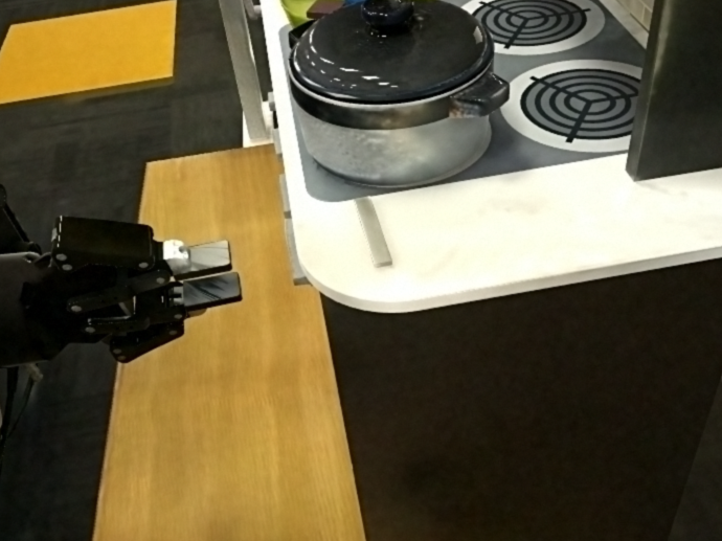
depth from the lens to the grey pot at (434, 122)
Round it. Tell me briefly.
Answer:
18 inches.
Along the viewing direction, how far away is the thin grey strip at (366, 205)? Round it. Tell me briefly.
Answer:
It's about 18 inches away.
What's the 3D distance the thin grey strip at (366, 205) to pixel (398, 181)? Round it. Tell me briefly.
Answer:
It comes to 1 inch.
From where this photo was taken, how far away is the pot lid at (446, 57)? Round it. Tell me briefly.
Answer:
Its depth is about 17 inches.
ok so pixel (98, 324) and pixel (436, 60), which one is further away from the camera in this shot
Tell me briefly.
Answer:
Pixel (98, 324) lies farther out.
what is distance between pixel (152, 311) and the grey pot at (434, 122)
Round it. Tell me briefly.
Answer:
Close to 9 inches.
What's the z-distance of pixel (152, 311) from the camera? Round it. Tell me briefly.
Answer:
That's 21 inches.
